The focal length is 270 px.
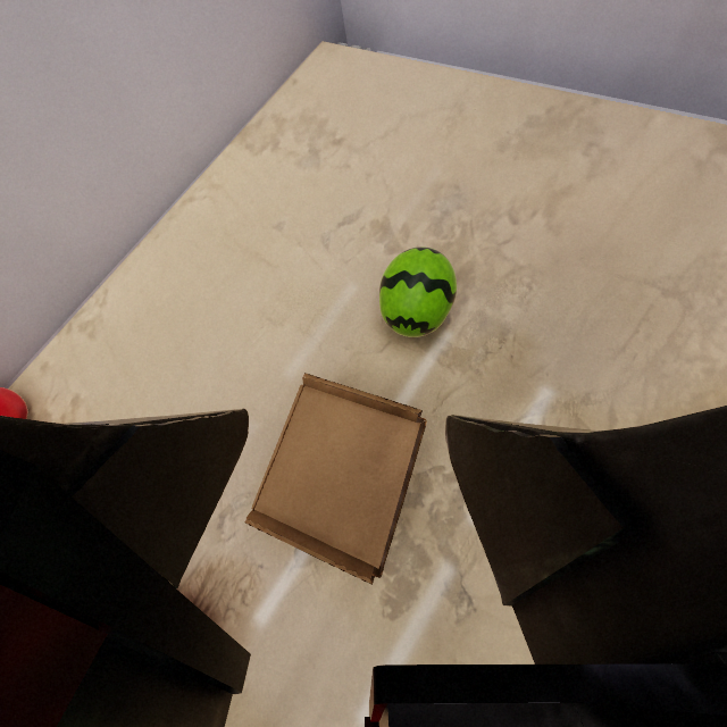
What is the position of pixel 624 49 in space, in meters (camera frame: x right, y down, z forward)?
(0.320, -0.385, 0.336)

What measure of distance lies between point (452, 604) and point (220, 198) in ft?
1.769

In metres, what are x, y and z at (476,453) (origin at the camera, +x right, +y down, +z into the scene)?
(0.038, 0.030, 0.092)

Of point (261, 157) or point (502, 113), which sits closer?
point (502, 113)

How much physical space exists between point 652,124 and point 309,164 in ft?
1.355

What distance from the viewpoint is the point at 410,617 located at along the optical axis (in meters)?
0.219

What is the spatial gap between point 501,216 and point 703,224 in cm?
18.7

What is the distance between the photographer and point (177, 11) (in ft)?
1.033

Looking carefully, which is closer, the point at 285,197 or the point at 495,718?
the point at 495,718

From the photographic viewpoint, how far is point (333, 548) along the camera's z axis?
0.190 metres

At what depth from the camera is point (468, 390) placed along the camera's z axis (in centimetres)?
26.2

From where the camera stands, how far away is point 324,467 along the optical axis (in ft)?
0.672

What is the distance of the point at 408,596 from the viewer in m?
0.223

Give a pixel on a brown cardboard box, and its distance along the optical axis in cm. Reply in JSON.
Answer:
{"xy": [322, 478], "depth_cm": 20.3}

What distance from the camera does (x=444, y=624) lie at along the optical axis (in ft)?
0.704

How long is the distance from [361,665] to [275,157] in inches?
22.94

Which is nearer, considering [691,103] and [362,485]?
[362,485]

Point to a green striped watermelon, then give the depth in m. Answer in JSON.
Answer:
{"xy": [402, 285], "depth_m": 0.230}

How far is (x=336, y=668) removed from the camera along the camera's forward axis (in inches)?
8.56
